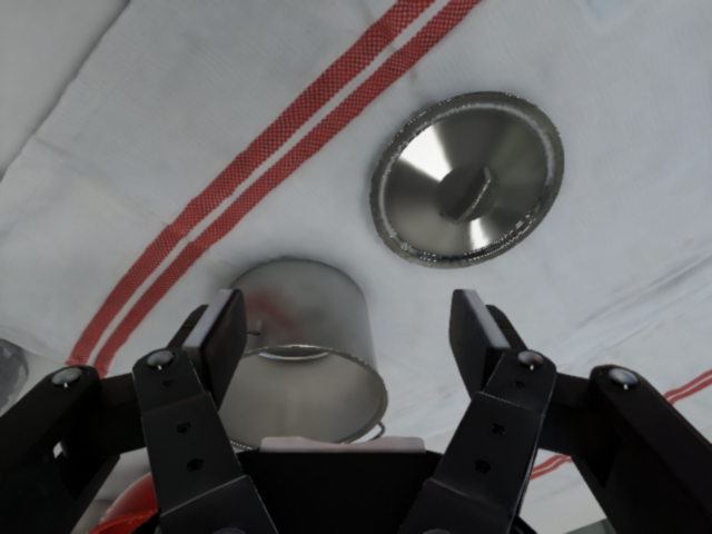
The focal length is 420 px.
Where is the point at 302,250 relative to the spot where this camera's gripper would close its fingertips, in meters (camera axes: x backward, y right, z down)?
(-0.083, -0.027, -0.022)

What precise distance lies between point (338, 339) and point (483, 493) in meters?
0.136

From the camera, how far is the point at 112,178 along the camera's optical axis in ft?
0.642

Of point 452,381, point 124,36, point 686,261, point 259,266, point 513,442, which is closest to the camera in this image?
point 513,442

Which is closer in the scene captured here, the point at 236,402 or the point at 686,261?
the point at 236,402

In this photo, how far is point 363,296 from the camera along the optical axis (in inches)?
9.71

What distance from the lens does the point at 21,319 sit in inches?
9.57

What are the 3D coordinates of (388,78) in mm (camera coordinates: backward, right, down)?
(-180, 14, -81)

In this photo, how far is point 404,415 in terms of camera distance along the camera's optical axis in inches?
13.75

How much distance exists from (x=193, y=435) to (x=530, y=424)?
5.8 centimetres

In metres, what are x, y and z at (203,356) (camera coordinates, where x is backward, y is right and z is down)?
(-0.107, -0.039, 0.023)

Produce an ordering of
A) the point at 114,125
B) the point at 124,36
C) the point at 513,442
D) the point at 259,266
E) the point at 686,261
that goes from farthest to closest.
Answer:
the point at 686,261, the point at 259,266, the point at 114,125, the point at 124,36, the point at 513,442

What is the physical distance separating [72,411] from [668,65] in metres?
0.252

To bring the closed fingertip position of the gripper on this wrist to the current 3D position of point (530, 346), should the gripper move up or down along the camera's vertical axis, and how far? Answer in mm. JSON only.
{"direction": "down", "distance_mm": 45}

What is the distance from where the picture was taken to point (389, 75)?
17.9cm

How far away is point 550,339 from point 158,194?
0.270 metres

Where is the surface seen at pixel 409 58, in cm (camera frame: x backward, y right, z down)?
(-17.6, 2.3, -8.8)

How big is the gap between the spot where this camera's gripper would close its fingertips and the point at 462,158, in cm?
9.8

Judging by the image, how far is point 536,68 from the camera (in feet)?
0.601

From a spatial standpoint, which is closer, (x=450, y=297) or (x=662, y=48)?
(x=662, y=48)

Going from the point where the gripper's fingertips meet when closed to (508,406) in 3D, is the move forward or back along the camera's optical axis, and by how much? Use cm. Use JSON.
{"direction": "back", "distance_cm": 7.3}

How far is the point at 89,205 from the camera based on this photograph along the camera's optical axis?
20.3cm

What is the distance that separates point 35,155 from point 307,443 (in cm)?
18.7

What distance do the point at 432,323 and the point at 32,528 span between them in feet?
0.762

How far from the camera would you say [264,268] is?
22.6 cm

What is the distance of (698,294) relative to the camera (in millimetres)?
287

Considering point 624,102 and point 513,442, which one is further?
point 624,102
